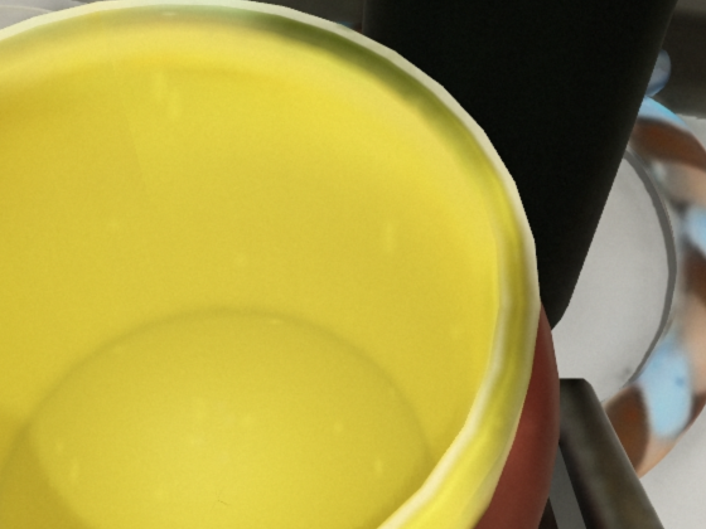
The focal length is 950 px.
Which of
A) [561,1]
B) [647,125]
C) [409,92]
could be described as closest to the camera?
[409,92]

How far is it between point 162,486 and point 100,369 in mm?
11

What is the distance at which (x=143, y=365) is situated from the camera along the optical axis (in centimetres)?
7.2

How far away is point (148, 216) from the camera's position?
6.3 centimetres

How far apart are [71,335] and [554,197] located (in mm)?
82

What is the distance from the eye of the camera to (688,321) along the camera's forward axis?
0.174 meters

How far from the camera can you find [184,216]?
6.4cm

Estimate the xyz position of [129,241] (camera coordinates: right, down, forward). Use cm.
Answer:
(-1.5, -0.2, 6.4)

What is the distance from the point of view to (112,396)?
7.0 centimetres

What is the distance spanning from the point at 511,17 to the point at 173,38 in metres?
0.063

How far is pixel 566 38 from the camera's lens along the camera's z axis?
10.7 centimetres

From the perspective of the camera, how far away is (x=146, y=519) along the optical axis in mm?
65

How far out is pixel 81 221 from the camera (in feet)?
0.198

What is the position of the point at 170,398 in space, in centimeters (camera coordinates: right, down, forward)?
(-1.4, 1.0, 7.0)

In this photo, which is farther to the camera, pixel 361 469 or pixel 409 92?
pixel 361 469

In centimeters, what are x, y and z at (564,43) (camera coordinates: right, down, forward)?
(2.4, -2.5, 10.8)

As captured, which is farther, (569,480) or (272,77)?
(569,480)

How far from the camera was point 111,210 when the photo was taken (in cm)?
6.1

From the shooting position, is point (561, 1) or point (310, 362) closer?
point (310, 362)

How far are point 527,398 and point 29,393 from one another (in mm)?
39

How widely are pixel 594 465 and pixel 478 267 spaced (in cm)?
3.4

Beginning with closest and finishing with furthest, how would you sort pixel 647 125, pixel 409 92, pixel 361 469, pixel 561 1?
pixel 409 92 → pixel 361 469 → pixel 561 1 → pixel 647 125

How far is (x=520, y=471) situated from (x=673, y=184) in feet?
0.532
